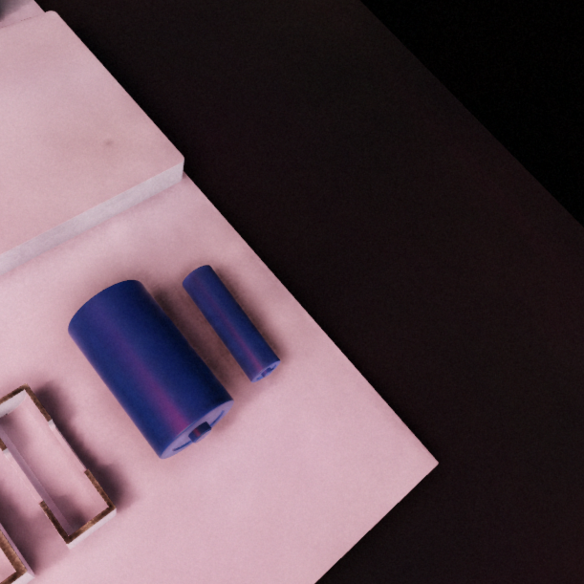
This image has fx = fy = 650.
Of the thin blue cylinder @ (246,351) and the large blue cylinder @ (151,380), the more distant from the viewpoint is the thin blue cylinder.
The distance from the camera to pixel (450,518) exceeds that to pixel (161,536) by 3cm.
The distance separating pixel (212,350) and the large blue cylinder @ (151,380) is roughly 5cm.
